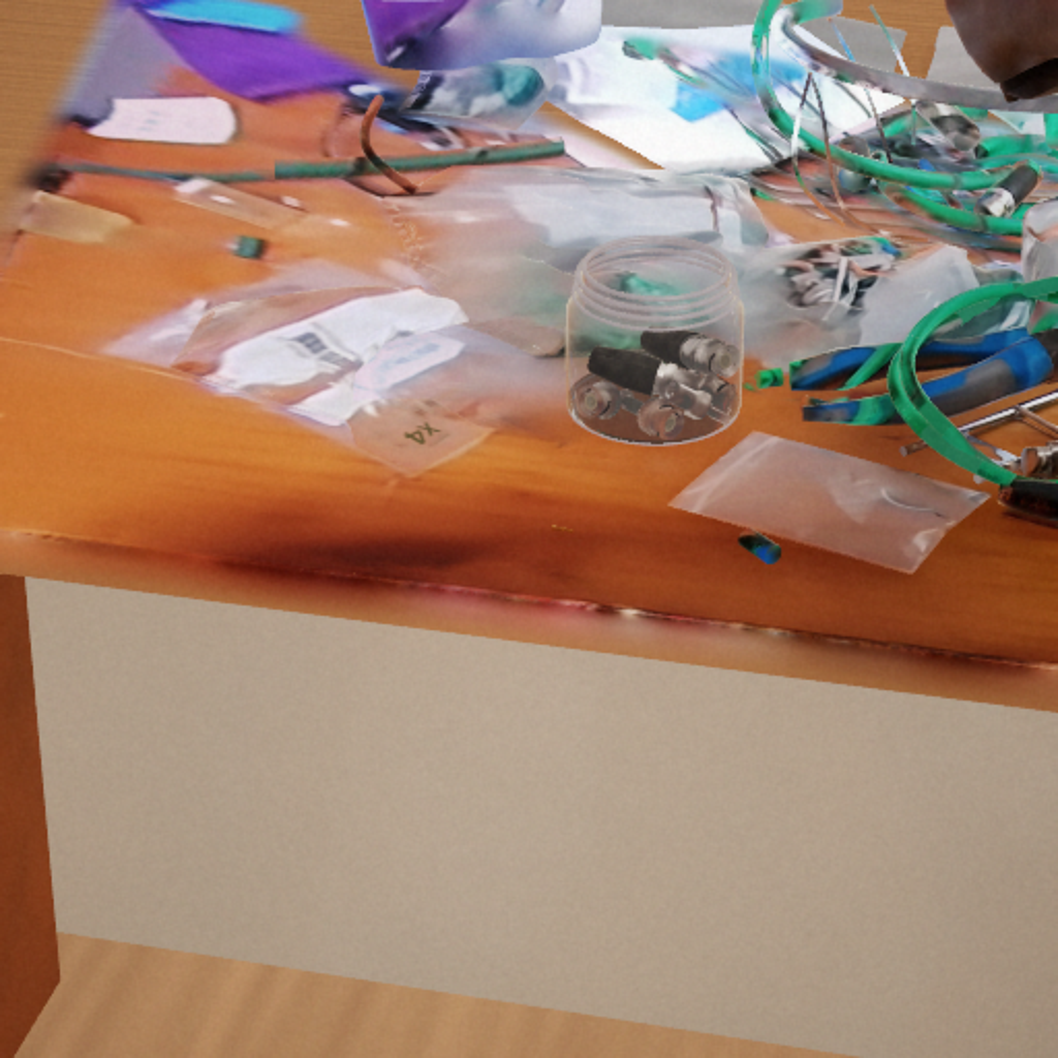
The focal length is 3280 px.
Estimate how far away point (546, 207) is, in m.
1.42
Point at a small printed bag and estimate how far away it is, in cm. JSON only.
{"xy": [389, 434], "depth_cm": 129.0}
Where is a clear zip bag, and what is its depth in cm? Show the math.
Pixel: (862, 501)
Edges: (708, 469), (948, 533)
Apparent size = sqrt((948 - 708)^2 + (533 - 469)^2) = 248 px
True size ≈ 9.9 cm
Depth = focal length * true size / apparent size = 3280 * 9.9 / 248 = 130.9 cm
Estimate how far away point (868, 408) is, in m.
1.29
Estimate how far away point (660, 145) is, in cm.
149.3
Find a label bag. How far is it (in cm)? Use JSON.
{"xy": [279, 348], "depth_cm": 133.8}
